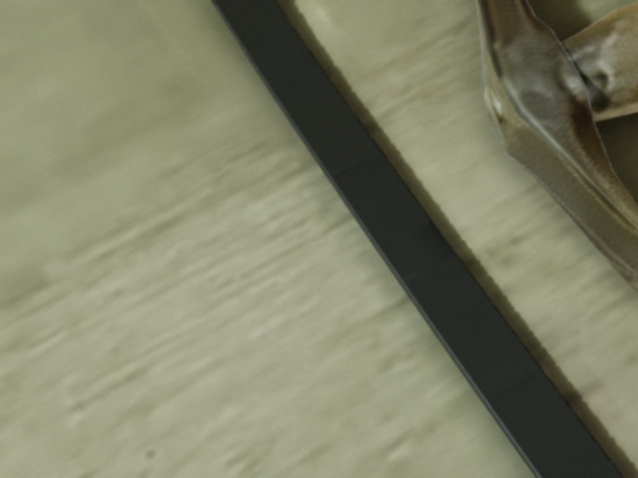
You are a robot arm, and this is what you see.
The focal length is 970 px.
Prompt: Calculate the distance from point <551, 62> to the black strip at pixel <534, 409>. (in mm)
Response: Roughly 91 millimetres

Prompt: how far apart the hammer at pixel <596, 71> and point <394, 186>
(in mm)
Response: Roughly 61 millimetres

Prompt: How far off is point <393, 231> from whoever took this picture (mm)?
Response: Roughly 255 millimetres

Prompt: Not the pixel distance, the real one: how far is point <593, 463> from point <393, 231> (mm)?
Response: Roughly 76 millimetres

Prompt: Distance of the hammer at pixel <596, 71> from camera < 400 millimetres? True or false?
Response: True

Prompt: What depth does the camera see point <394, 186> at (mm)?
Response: Roughly 261 millimetres

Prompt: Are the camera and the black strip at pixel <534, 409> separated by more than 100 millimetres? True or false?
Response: True

